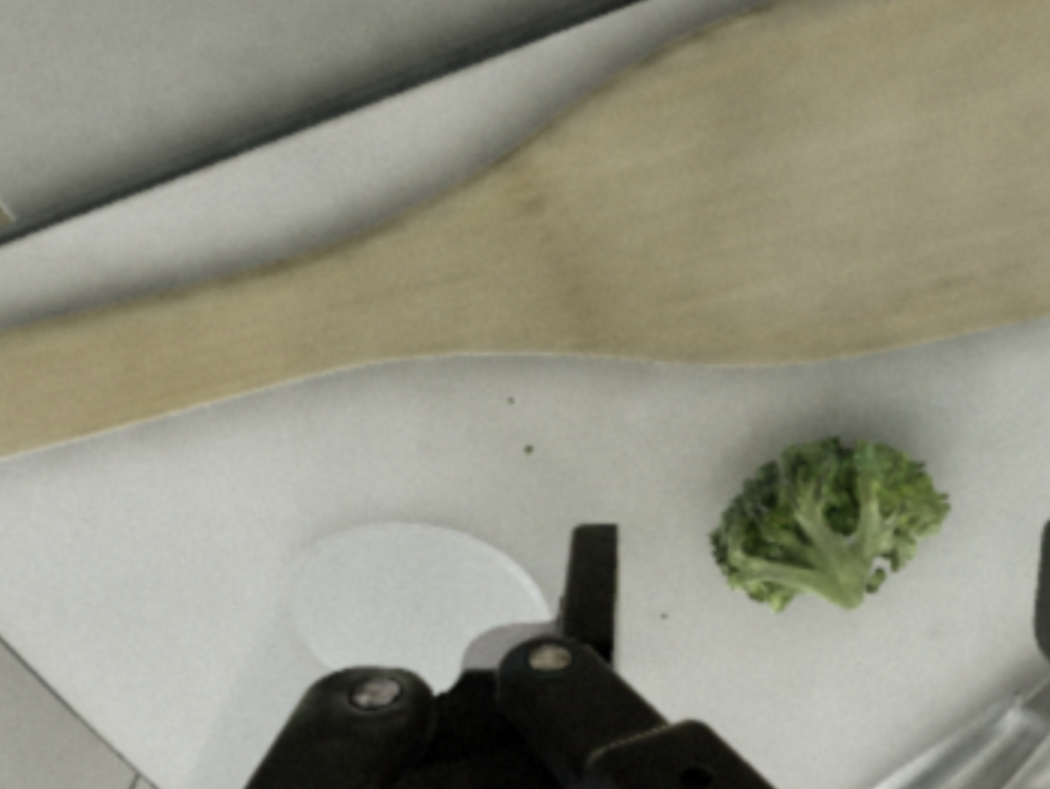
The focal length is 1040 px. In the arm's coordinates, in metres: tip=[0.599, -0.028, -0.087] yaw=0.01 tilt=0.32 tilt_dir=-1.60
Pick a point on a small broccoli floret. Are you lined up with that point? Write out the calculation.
Small broccoli floret: at (867, 507)
Going straight down, the gripper lands at: (812, 514)
Gap right in the image ≈ 0.009 m
Gap up in the image ≈ 0.001 m
Image right, in the arm's axes = (cos(yaw), sin(yaw)) = (cos(0.01), sin(0.01)) = (1.000, 0.010)
Image up, in the arm's axes = (-sin(yaw), cos(yaw)) = (-0.010, 1.000)
Move = gap right × image right + gap up × image up = 0.009 × (1.000, 0.010) + 0.001 × (-0.010, 1.000) = (0.009, 0.001) m
New position = tip + move = (0.599, -0.028) + (0.009, 0.001) = (0.608, -0.027) m
Length of the move = √(0.009² + 0.001²) = 0.009 m
Lined up (within 0.02 m)? 0.009 < 0.02, so yes
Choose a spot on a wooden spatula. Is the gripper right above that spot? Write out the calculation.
Wooden spatula: at (711, 230)
Going straight down, the gripper lands at: (812, 514)
Gap right in the image ≈ -0.018 m
Gap up in the image ≈ 0.046 m
Image right, in the arm's axes = (cos(yaw), sin(yaw)) = (cos(0.01), sin(0.01)) = (1.000, 0.010)
Image up, in the arm's axes = (-sin(yaw), cos(yaw)) = (-0.010, 1.000)
Move = gap right × image right + gap up × image up = -0.018 × (1.000, 0.010) + 0.046 × (-0.010, 1.000) = (-0.018, 0.046) m
New position = tip + move = (0.599, -0.028) + (-0.018, 0.046) = (0.581, 0.018) m
Length of the move = √((-0.018)² + 0.046²) = 0.049 m
Lined up (within 0.02 m)? 0.049 ≥ 0.02, so no
